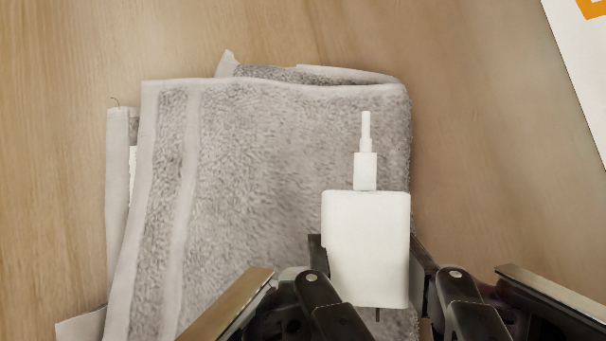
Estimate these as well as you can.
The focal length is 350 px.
- range to the spot at pixel <548, 274>: 221 mm
- range to the white charger at <374, 234>: 147 mm
- range to the spot at pixel <97, 280>: 210 mm
- range to the spot at pixel <282, 16>: 244 mm
- range to the spot at pixel <45, 62>: 231 mm
